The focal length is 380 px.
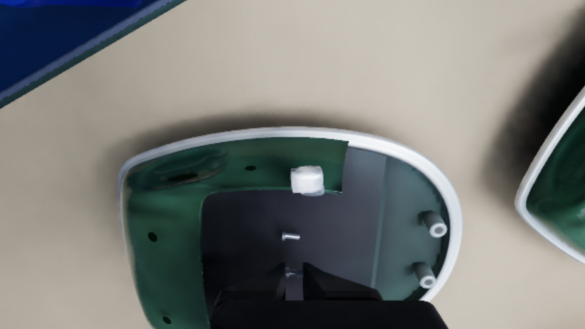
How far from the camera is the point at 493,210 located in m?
0.241

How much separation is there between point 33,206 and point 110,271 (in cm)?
6.5

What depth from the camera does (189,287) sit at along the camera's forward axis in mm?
183

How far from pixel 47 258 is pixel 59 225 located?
0.030 metres

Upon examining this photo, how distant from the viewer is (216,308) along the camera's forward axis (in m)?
0.118

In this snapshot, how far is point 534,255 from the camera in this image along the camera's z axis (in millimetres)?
256

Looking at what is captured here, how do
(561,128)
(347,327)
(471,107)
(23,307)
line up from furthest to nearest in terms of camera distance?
(23,307) > (471,107) > (561,128) > (347,327)

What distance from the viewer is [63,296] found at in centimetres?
26.8

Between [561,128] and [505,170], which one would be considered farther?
[505,170]

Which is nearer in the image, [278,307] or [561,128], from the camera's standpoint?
[278,307]

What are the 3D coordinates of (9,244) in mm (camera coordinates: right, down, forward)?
(-190, 53, 249)

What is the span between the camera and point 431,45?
20.0 cm

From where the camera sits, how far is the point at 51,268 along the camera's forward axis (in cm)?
25.8

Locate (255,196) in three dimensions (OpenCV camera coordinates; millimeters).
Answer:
(-20, 17, 201)

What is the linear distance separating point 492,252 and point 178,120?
0.719 ft

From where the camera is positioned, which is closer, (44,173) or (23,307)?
(44,173)

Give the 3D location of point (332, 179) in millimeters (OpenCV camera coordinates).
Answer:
(17, 7, 164)

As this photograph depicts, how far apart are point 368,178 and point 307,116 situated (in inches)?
1.99

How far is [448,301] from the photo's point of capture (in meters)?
0.272

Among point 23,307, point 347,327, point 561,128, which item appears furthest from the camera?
point 23,307

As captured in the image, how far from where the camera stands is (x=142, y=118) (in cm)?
21.4

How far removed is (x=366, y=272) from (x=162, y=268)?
0.114 meters

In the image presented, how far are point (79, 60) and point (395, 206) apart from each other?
192 mm
